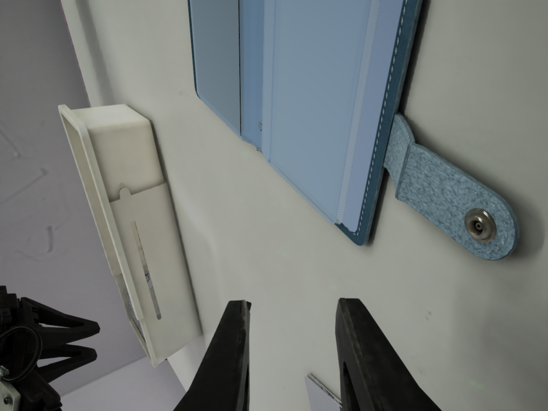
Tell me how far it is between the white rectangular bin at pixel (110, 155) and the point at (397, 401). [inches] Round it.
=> 14 in
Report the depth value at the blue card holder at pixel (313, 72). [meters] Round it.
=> 0.17 m
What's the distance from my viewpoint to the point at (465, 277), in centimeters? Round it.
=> 15 cm
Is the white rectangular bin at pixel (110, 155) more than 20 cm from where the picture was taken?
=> Yes
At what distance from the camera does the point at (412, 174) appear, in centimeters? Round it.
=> 14 cm
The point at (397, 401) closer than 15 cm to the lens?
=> Yes
